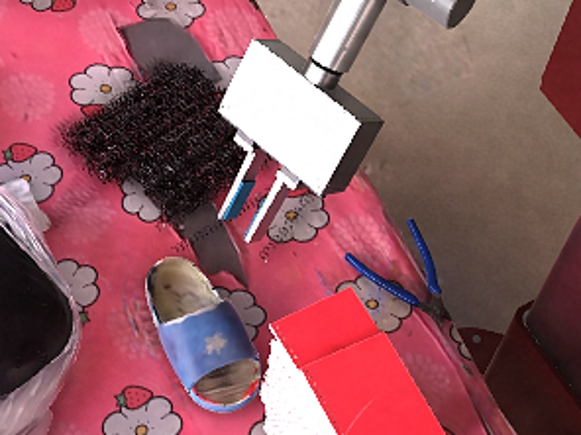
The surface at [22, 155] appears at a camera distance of 1.4 m.
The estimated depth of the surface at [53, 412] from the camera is 1.2 m.
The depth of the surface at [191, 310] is 1.3 m.
